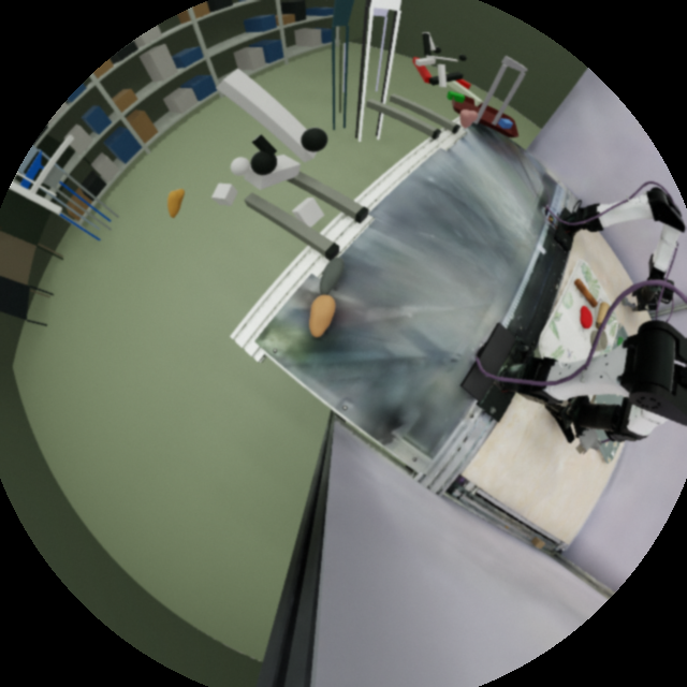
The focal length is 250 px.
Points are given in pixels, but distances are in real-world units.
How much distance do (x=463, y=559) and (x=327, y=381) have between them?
0.40 m

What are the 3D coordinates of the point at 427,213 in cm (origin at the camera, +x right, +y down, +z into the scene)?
(21.4, -33.1, 56.3)

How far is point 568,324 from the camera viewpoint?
1.765 ft

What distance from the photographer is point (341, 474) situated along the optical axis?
236 millimetres

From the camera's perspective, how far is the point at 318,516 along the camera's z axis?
6.73 inches

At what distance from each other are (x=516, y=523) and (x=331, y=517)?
0.80 m

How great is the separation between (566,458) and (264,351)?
0.89 meters

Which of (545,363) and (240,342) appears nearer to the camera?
(545,363)

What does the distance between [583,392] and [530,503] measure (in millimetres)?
451

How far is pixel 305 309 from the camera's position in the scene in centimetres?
52.6

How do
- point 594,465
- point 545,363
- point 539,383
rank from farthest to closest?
point 594,465, point 545,363, point 539,383

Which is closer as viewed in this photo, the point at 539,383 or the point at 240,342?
the point at 539,383

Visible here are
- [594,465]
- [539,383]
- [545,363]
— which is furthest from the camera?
[594,465]

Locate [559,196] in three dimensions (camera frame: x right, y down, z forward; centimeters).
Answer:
(82.4, -55.8, 60.1)

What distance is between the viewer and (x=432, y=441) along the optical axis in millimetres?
494

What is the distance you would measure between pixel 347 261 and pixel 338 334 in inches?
6.49

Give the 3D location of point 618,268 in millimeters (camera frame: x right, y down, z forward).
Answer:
(1170, -317, 584)

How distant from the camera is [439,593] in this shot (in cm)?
10.3

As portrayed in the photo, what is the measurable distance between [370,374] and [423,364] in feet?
0.37

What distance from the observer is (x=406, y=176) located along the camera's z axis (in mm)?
586

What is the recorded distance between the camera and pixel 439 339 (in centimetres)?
52.2

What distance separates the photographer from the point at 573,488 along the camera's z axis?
1.573ft

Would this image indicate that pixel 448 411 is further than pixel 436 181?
No
